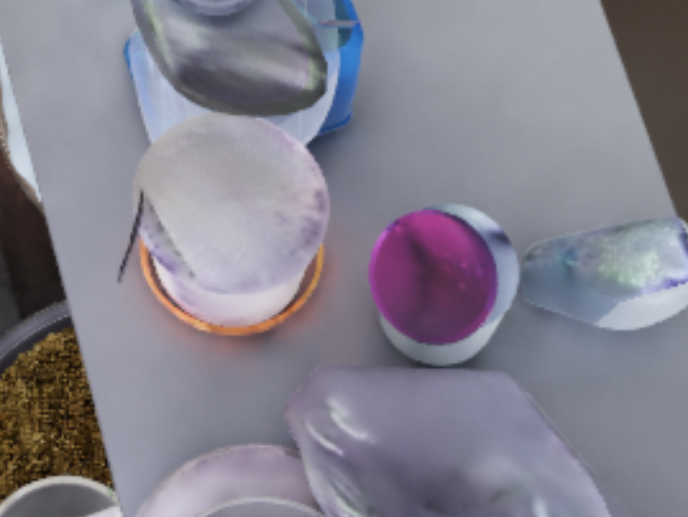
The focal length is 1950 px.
(1) Distance, pixel (11,246) to the translucent packet at (658,262)? Answer in feet. Round it.
Solution: 5
(2) For the log: distance between pixel (438,52) and pixel (126,200)? Answer in feet. Round it.
Solution: 1
(3) For the log: distance between pixel (528,272) and pixel (116,303)? Answer in feet. Round it.
Solution: 1
(4) Given pixel (65,346) and the translucent packet at (658,262), return the one closer to the camera.
Solution: translucent packet at (658,262)
(5) What's the depth to pixel (116,303)? Answer in feet. Round it.
Solution: 5
